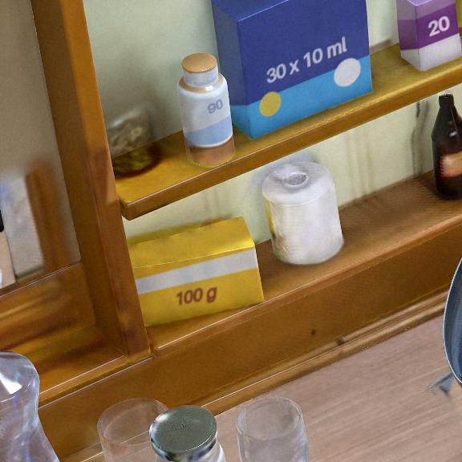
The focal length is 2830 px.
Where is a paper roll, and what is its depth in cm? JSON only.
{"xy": [295, 233], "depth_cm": 295.0}
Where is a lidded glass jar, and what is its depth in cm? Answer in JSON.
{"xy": [194, 430], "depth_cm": 270.3}
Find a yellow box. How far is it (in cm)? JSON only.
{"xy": [174, 284], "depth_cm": 289.0}
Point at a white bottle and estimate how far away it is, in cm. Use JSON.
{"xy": [210, 140], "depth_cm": 280.3}
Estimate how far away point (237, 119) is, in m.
2.869
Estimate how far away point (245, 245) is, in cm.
288.6
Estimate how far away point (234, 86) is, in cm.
284.0
